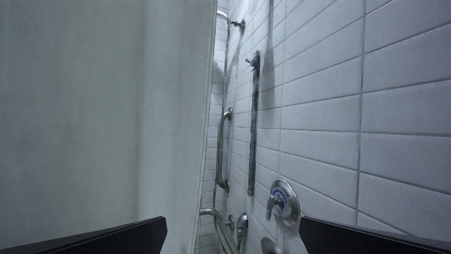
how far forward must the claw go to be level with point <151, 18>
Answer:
12 centimetres
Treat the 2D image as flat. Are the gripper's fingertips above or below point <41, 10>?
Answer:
Below
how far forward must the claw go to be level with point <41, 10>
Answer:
3 centimetres
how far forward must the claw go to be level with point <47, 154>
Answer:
1 centimetre
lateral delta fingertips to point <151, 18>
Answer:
Left 8 centimetres
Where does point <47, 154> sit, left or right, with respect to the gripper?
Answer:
Left
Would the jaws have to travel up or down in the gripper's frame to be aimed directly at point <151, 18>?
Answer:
Up
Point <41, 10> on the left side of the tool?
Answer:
Yes
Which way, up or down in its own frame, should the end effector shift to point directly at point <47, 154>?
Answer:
Up
